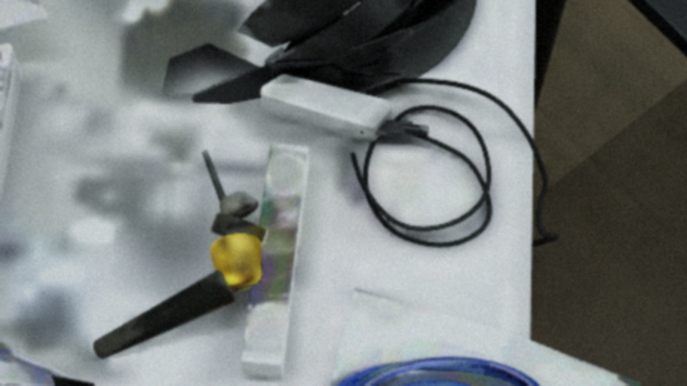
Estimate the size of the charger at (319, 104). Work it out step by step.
Actual size: about 12.5 cm
Opposite edges: (261, 88), (425, 135)
Size in pixels = sqrt((425 - 261)^2 + (135 - 88)^2) = 171 px
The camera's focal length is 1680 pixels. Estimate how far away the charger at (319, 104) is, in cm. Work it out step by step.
Depth = focal length * actual size / size in pixels = 1680 * 12.5 / 171 = 122.8 cm
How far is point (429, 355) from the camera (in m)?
1.170
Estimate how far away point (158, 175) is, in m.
1.231
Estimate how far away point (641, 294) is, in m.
1.978
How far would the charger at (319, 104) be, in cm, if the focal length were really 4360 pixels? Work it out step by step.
Depth = focal length * actual size / size in pixels = 4360 * 12.5 / 171 = 318.7 cm
